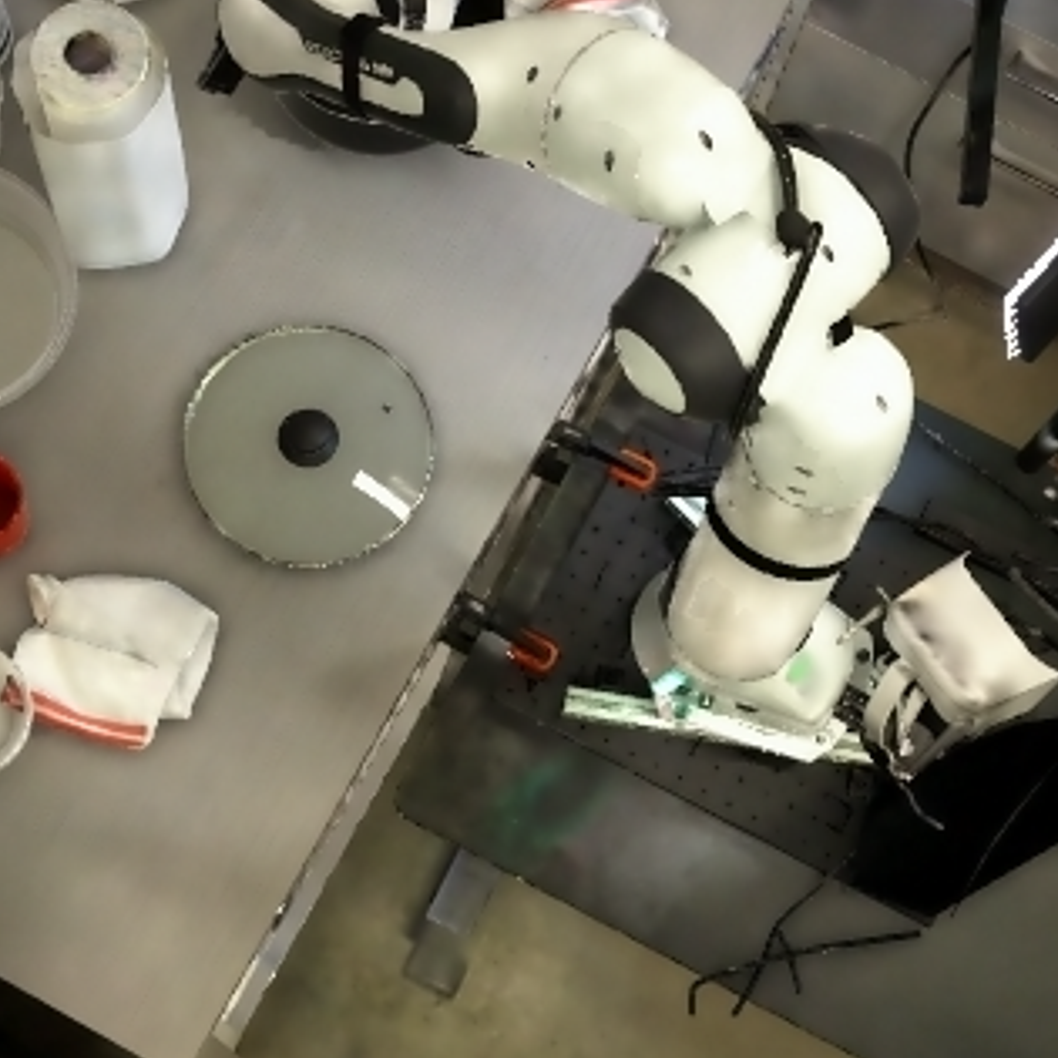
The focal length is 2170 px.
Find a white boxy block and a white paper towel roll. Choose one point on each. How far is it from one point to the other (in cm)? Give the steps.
White boxy block: at (985, 690), depth ≈ 185.5 cm
White paper towel roll: at (115, 186), depth ≈ 199.0 cm
Gap in the image plane ≈ 88.9 cm
Depth gap = 199.0 − 185.5 = 13.5 cm
Straight-line distance = √(gap in the image plane² + depth gap²) = √(88.9² + 13.5²) = 89.9 cm
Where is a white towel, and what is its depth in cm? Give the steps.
Pixel: (149, 653)
Opposite edges: (20, 640), (204, 675)
Span in pixels = √((204 − 20)² + (675 − 640)²) = 187 px
True span ≈ 17.8 cm
Depth = focal length × true span / span in pixels = 2170 × 17.8 / 187 = 206.6 cm
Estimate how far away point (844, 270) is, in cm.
135.9
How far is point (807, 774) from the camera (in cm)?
202.0
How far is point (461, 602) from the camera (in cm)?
201.5
